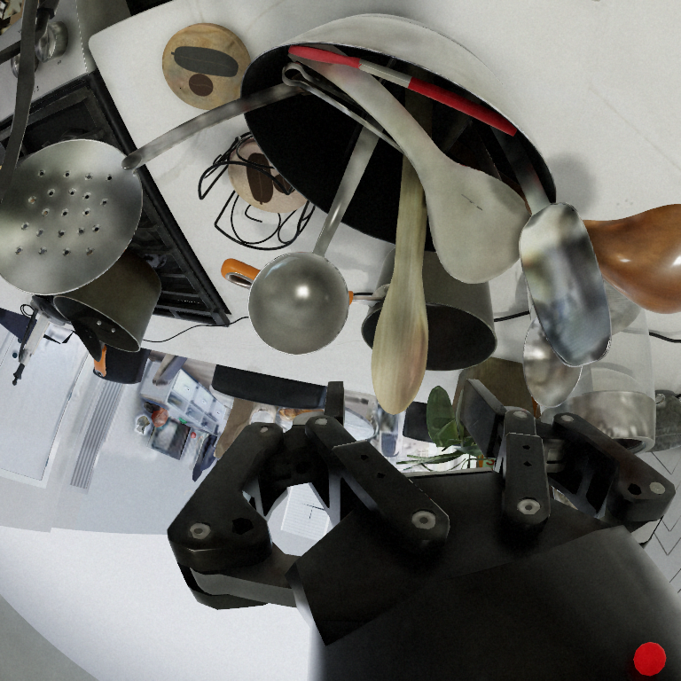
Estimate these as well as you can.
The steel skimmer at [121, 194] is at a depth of 0.140 meters.
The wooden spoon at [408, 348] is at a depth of 0.234 meters.
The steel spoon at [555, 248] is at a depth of 0.173 meters.
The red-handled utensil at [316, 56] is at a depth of 0.149 meters.
